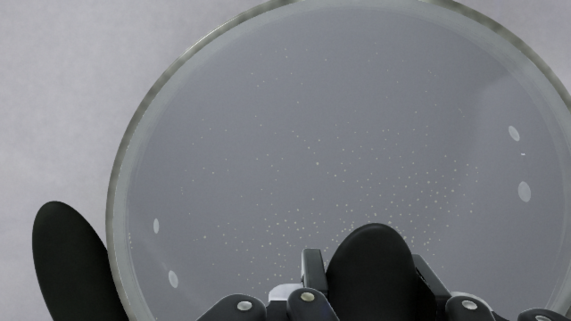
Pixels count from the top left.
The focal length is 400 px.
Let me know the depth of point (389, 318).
14 centimetres
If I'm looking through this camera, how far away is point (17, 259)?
32 centimetres
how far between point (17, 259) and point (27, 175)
7 centimetres
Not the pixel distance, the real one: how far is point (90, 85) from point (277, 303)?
25 centimetres
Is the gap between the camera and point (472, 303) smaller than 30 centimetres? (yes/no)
Yes
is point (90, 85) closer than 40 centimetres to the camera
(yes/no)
Yes
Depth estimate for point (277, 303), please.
13 centimetres
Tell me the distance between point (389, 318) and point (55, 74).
28 centimetres
